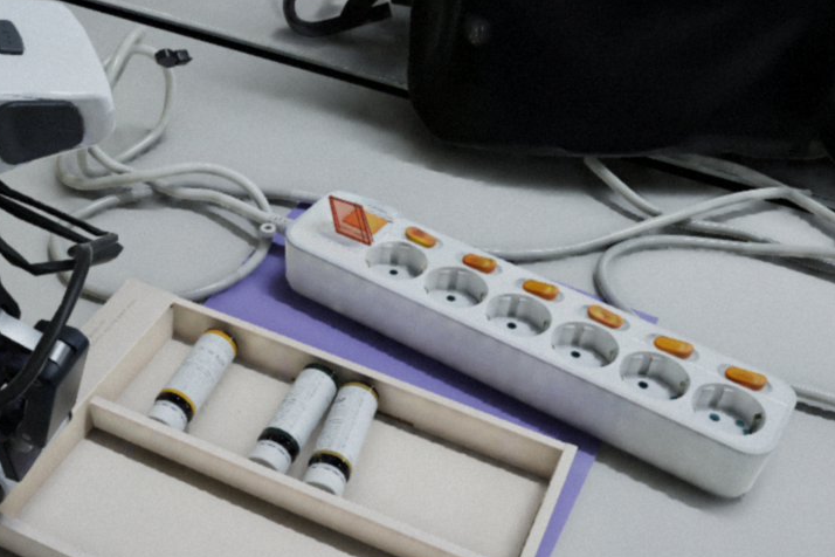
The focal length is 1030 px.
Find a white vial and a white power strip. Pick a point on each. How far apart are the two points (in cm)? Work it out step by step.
White vial: at (205, 356), depth ≈ 59.5 cm
White power strip: at (674, 421), depth ≈ 55.1 cm
Difference in the image plane ≈ 25.8 cm
Depth difference = 59.5 - 55.1 = 4.4 cm
Distance = √(difference in the image plane² + depth difference²) = √(25.8² + 4.4²) = 26.2 cm
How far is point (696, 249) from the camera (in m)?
0.728
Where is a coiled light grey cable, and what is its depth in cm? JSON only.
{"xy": [228, 194], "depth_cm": 75.1}
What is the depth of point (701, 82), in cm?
71.5
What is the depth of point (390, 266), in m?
0.667
